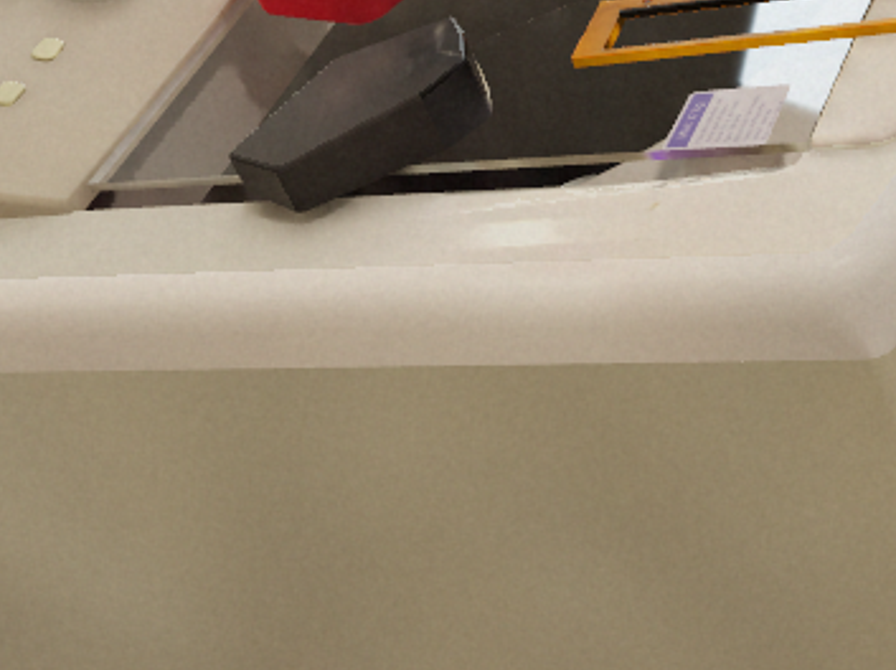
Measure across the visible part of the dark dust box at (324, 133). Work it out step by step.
Physical size ≈ 13.9 cm
Edges: (237, 172), (476, 66)
Size in pixels = √((476 - 237)² + (172 - 66)²) = 261 px
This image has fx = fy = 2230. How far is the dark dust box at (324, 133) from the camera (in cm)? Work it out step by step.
Depth = focal length × physical size / size in pixels = 2230 × 13.9 / 261 = 118.8 cm
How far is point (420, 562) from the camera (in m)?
1.214
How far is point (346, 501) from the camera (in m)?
1.207
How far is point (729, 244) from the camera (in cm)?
102.4
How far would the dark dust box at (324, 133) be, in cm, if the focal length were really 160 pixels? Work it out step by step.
Depth = focal length × physical size / size in pixels = 160 × 13.9 / 261 = 8.5 cm
